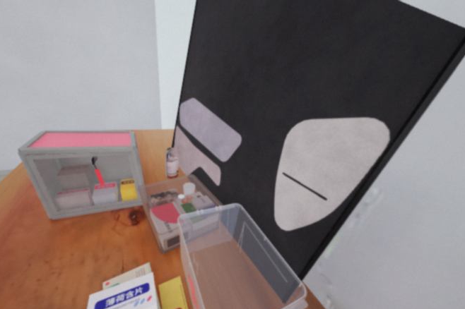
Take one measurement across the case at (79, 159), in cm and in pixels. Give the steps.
Real size: about 31.1 cm
Edges: (75, 130), (88, 213)
Size in the image = sqrt((88 - 75)^2 + (213 - 130)^2) = 84 px
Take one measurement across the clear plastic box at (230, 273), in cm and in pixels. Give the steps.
Real size: about 21.9 cm
Edges: (187, 284), (285, 260)
Size in the image = sqrt((285 - 187)^2 + (284 - 260)^2) = 101 px
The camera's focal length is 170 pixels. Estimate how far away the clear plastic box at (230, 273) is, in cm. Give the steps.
Distance from the camera = focal length * real size / size in the image = 170 * 21.9 / 101 = 36.9 cm
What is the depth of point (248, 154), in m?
0.510
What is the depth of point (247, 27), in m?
0.510
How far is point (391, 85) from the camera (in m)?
0.259
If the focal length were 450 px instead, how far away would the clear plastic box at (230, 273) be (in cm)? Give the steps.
Distance from the camera = focal length * real size / size in the image = 450 * 21.9 / 101 = 97.6 cm
